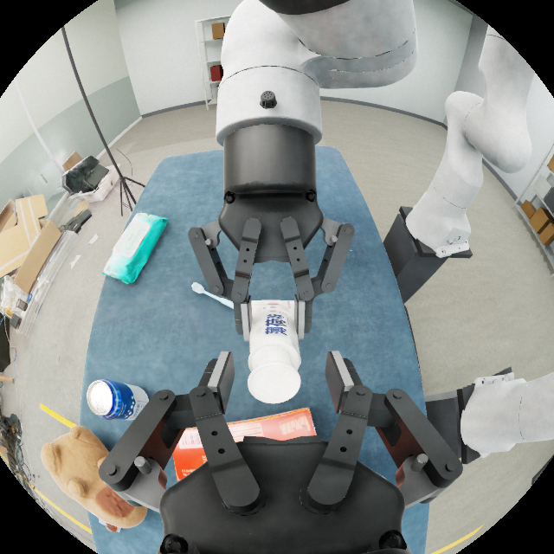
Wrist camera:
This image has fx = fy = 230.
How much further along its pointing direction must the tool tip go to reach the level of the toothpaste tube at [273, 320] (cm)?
4.4 cm

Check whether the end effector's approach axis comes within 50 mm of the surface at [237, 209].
no

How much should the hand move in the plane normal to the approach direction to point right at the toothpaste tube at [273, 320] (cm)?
left 0.5 cm, up 1.2 cm

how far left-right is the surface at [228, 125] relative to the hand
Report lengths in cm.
left 3.6 cm

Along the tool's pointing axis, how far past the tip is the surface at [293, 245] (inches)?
1.9 in

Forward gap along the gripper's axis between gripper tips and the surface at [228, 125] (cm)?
3.3 cm

